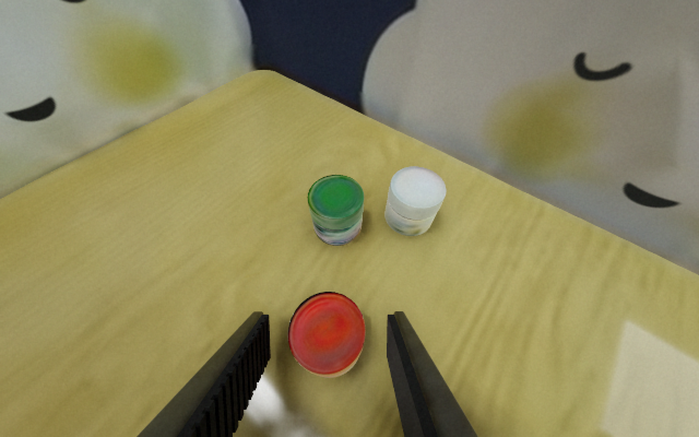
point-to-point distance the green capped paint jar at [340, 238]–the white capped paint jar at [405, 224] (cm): 4.2
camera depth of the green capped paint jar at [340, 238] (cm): 16.2
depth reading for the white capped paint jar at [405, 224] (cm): 16.4
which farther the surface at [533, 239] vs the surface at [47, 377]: surface at [533, 239]
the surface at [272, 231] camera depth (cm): 17.7
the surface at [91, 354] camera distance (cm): 13.5
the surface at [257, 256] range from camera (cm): 16.7
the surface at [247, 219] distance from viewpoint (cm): 18.2
